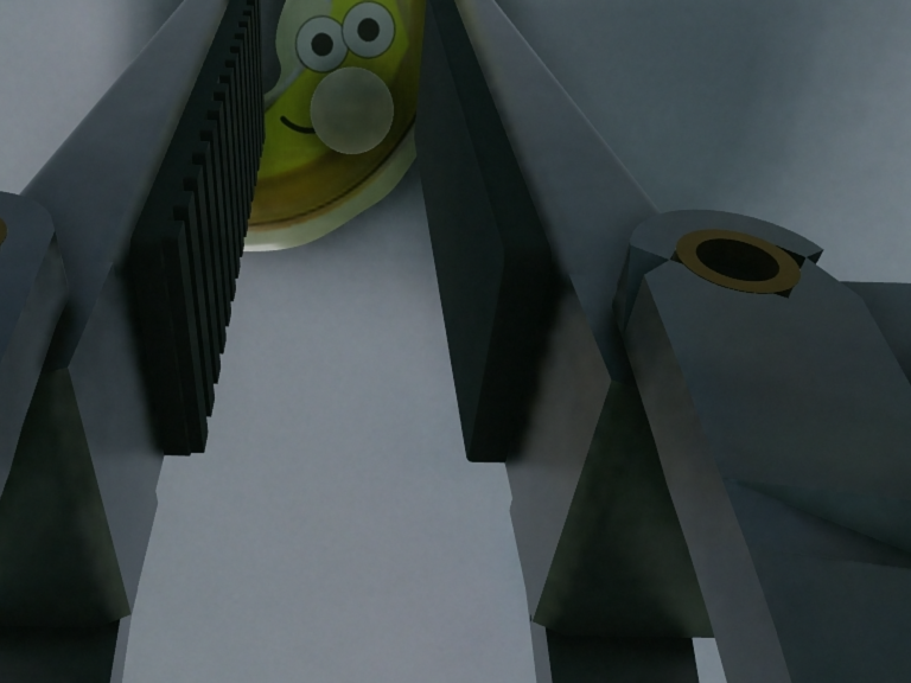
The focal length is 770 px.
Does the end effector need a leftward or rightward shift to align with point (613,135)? right
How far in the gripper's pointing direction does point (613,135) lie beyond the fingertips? 2.0 centimeters
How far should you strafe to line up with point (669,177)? right by 5.6 centimeters
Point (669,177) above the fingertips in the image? no
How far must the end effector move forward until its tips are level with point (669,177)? 1.7 centimeters
